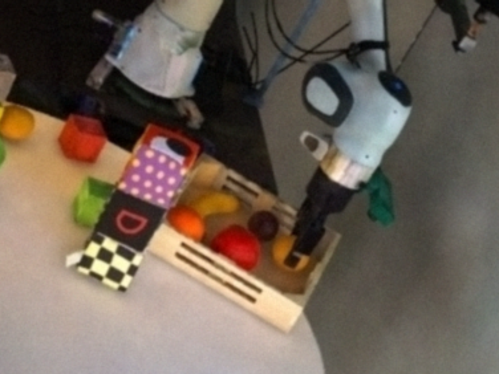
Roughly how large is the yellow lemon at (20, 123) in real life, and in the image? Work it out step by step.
True span ≈ 5.4 cm
Opposite edges: (1, 117), (33, 128)
Span in the image = √((33 - 1)² + (128 - 117)²) = 34 px
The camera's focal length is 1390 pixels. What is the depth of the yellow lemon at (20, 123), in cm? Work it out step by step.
Depth = focal length · true span / span in the image = 1390 · 5.4 / 34 = 220.8 cm
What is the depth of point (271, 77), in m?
2.905
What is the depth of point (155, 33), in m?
2.571
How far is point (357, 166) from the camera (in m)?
2.192
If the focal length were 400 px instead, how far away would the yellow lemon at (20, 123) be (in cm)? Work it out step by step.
Depth = focal length · true span / span in the image = 400 · 5.4 / 34 = 63.5 cm
